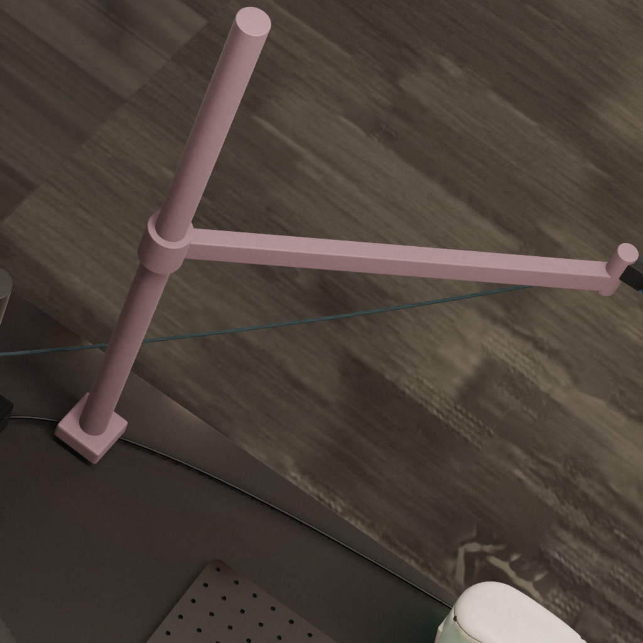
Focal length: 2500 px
**How distant is the surface at (x=238, y=41) from the surface at (x=390, y=589)?**
0.86 m

**What margin of depth does the surface at (x=347, y=623) have over the surface at (x=238, y=41)?**
0.60 m

**what is distance of the surface at (x=14, y=314) to the camera**
2.95 m

**Please report the distance between the lens and the surface at (x=129, y=431).**
2.90 m

**how far away is the surface at (x=14, y=314) from the surface at (x=347, y=623)**
0.54 m

**How far does the camera sit from the surface at (x=356, y=533)?**
2.91 m

**How far is the surface at (x=390, y=589) from me, looking through this camera?**
2.88 m

